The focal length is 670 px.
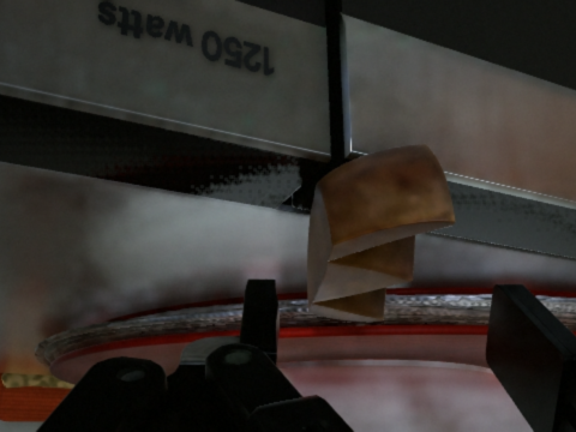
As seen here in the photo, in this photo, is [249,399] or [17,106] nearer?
[249,399]

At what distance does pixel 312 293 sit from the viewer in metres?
0.179

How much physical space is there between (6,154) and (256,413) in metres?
0.088

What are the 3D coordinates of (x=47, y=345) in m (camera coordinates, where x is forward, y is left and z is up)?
(0.339, 0.123, -0.066)

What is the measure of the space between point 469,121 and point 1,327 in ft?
0.871

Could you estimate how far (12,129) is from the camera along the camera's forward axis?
0.140 metres

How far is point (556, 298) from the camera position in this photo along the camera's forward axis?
0.854ft

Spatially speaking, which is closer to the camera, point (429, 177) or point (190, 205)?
point (429, 177)

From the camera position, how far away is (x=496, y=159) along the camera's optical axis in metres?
0.179

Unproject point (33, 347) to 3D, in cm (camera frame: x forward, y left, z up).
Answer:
(40.2, 15.5, -8.0)

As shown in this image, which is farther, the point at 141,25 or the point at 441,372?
the point at 441,372

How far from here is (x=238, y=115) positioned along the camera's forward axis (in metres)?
0.150

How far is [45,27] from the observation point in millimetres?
135

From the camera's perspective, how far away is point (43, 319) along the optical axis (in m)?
0.322

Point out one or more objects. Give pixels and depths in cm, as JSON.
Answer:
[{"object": "small brown wooden block", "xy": [407, 195], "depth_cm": 13.7}]

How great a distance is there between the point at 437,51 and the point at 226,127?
2.69 inches

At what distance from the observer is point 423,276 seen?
0.250 m
